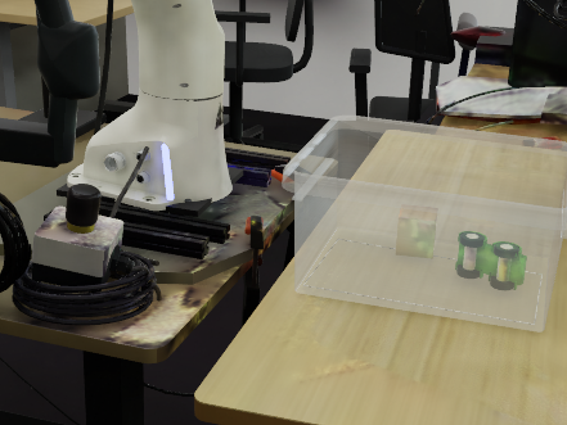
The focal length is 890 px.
Question: Which sits in front relative to the camera, pixel (536, 52) or the clear plastic bin @ (472, 260)?
Answer: the clear plastic bin @ (472, 260)

Question: At what distance from the camera does the emergency stop box @ (88, 245) appear? A rough figure will do. Say it as you would aloud.
Answer: ninety-four centimetres

Question: How long would a straight line from the emergency stop box @ (88, 245) to the clear plastic bin @ (472, 260) be? A rough figure will do. Say it as you would aloud.
Answer: forty centimetres

Question: Measured from the camera, is pixel (142, 396) farther than pixel (412, 361)?
Answer: yep

Question: For this image, determine the depth of pixel (525, 109). A rough figure will do. Say it as you would aloud.
Answer: one hundred ninety-nine centimetres

Question: what is distance of pixel (165, 202) to the camera
A rough figure will do. Say it as you would aloud.
Answer: one hundred eighteen centimetres

